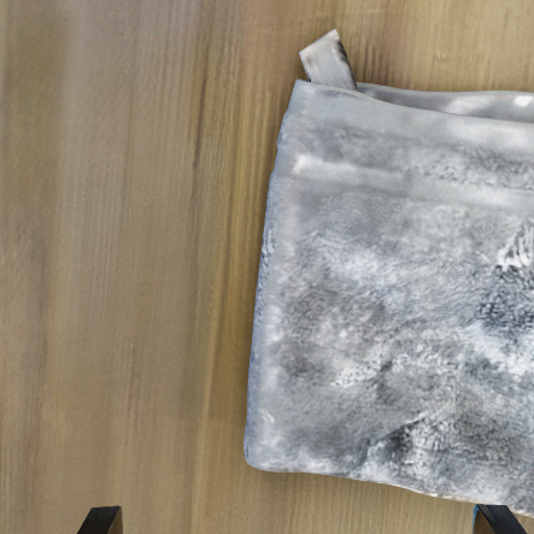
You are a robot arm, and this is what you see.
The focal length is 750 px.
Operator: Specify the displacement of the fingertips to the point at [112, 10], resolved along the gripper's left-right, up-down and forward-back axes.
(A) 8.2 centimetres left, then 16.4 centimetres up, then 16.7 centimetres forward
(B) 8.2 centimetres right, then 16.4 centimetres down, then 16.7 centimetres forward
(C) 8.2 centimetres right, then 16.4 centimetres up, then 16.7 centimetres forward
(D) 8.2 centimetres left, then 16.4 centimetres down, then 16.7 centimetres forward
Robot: A
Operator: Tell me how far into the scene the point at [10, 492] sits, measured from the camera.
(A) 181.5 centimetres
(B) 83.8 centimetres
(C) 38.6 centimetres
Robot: C
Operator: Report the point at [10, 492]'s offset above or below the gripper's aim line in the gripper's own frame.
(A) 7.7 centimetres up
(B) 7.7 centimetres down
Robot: B
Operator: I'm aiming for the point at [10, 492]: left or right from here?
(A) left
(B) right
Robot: A
